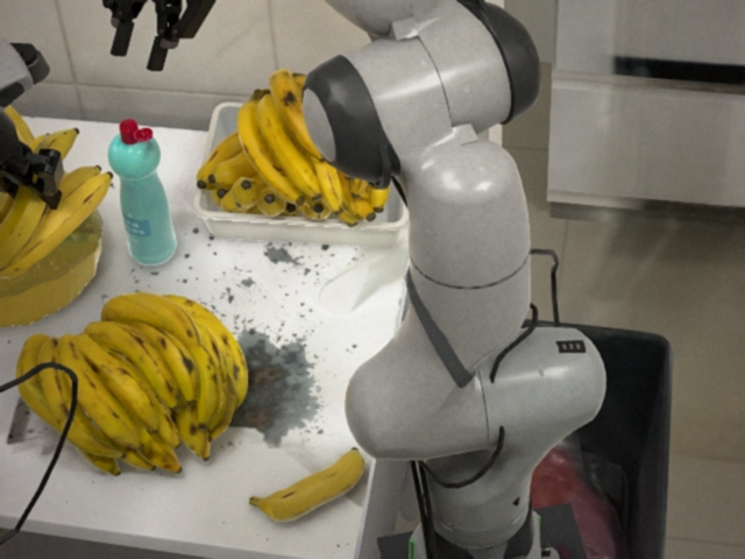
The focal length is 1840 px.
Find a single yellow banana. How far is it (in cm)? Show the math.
Pixel: (310, 490)
Edges: (264, 512), (364, 464)
Apparent size = √((364 − 264)² + (512 − 464)²) = 111 px
Physical size ≈ 13.1 cm
Depth = focal length × physical size ÷ apparent size = 1840 × 13.1 ÷ 111 = 217.2 cm
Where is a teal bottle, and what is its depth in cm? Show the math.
Pixel: (140, 225)
Edges: (120, 202), (165, 194)
Apparent size = √((165 − 120)² + (202 − 194)²) = 46 px
Physical size ≈ 5.8 cm
Depth = focal length × physical size ÷ apparent size = 1840 × 5.8 ÷ 46 = 232.0 cm
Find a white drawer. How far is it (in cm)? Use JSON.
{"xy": [628, 127], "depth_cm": 331.4}
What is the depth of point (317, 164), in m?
2.29
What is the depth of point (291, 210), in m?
2.36
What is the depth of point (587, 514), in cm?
259.7
